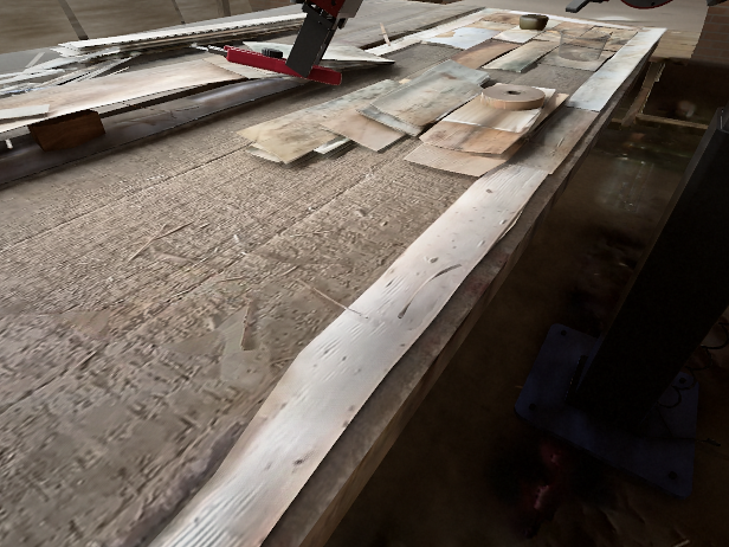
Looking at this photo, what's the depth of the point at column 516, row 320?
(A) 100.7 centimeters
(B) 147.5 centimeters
(B) 147.5 centimeters
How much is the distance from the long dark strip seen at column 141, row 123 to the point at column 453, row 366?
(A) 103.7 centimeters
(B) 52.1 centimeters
(A) 103.7 centimeters
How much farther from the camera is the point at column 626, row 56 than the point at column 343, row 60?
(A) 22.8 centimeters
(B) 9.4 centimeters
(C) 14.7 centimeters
(A) 22.8 centimeters
